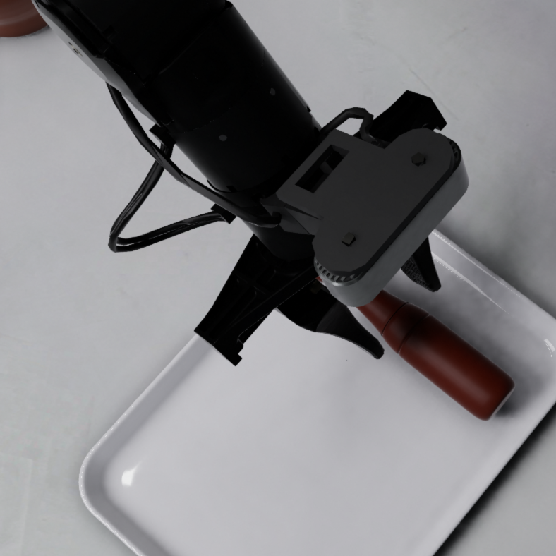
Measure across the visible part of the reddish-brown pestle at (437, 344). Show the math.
Actual size ≈ 3.1 cm
Edge pixels: (417, 371), (450, 329)
Size in the image = √((450 − 417)² + (371 − 329)²) = 53 px
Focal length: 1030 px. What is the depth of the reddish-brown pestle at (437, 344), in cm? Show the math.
Depth = focal length × actual size / size in the image = 1030 × 3.1 / 53 = 60.2 cm
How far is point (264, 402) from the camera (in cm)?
60.9
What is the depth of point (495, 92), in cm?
67.1
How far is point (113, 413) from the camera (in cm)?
61.7
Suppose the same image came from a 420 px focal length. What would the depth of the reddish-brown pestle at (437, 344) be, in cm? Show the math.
Depth = focal length × actual size / size in the image = 420 × 3.1 / 53 = 24.6 cm
